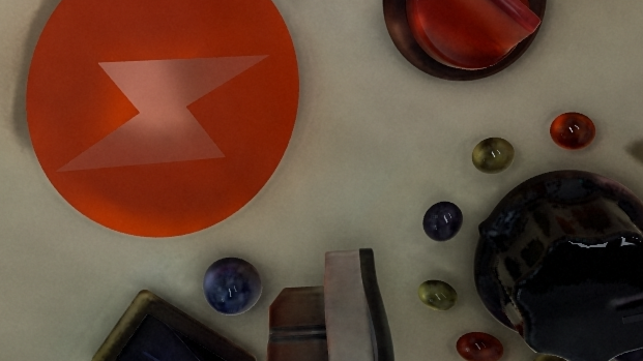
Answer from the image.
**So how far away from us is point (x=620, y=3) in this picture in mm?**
Measured from the camera, point (x=620, y=3) is 172 mm away.

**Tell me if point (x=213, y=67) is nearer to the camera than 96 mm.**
No.

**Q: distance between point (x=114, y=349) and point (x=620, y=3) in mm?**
From point (x=114, y=349) to point (x=620, y=3) it is 91 mm.

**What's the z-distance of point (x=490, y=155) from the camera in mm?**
The range from the camera to point (x=490, y=155) is 177 mm.

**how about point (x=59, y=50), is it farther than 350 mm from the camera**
No.

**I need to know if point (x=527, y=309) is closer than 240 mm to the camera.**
Yes.

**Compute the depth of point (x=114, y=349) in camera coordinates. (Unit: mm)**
Measured from the camera, point (x=114, y=349) is 185 mm away.

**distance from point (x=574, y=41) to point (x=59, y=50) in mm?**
Between point (x=574, y=41) and point (x=59, y=50), the distance is 74 mm.

